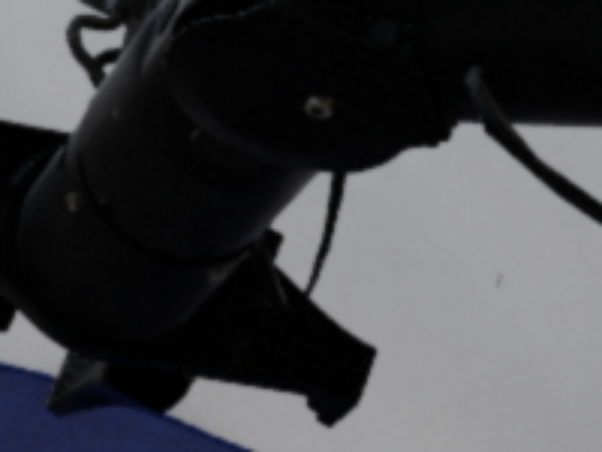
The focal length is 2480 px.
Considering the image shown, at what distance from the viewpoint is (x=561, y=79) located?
52.7 centimetres

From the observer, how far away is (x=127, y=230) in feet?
2.068

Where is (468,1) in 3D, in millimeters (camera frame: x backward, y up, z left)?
(-527, 47, -35)

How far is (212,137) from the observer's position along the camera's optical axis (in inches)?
22.94

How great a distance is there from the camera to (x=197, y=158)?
1.942 ft

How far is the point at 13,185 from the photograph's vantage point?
0.689 meters

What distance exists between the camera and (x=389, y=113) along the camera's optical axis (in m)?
0.549

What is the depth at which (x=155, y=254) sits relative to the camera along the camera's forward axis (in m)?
0.639

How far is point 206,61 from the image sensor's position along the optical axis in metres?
0.550

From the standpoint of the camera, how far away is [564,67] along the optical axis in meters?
0.524

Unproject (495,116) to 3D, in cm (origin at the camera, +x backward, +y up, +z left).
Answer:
(-50.7, 2.2, -3.9)
